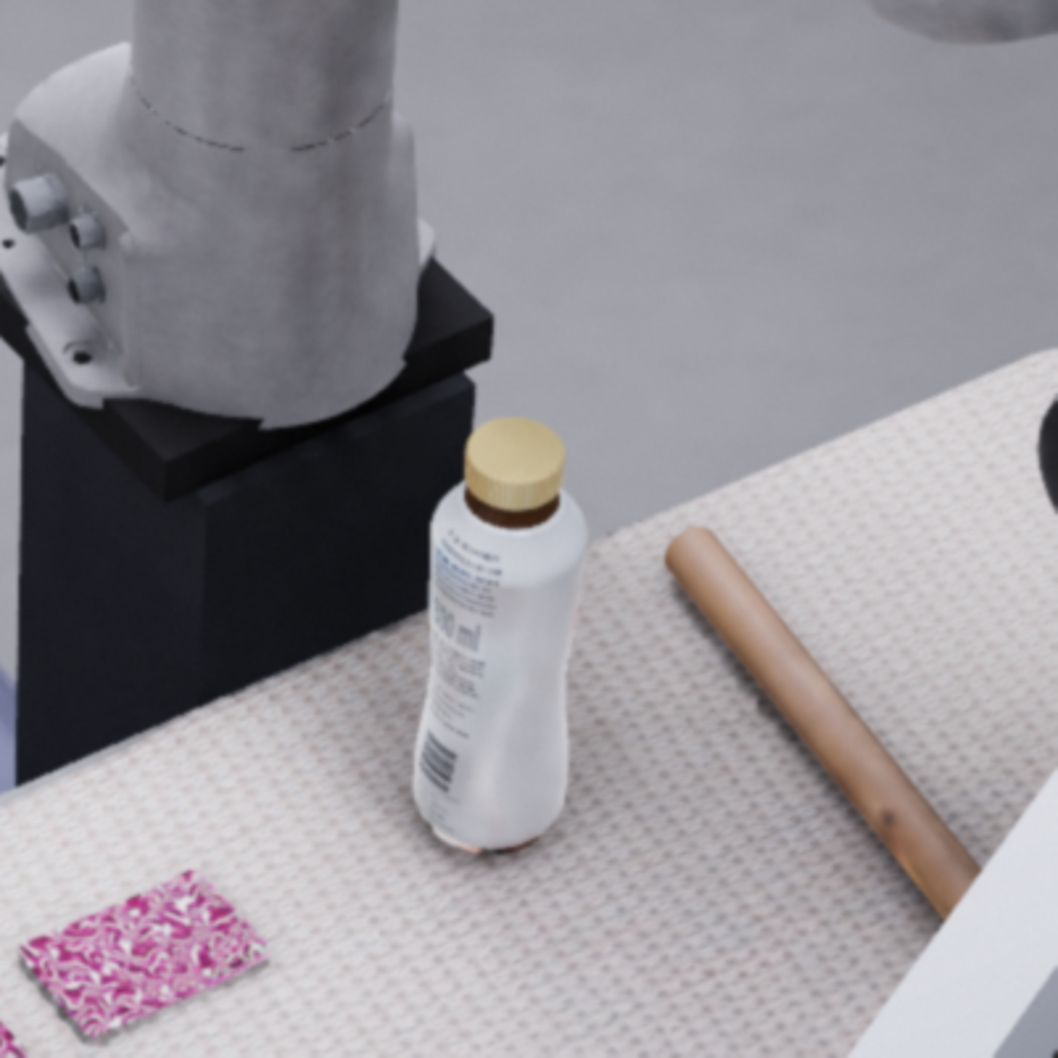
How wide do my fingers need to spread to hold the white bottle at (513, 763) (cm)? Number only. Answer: 5
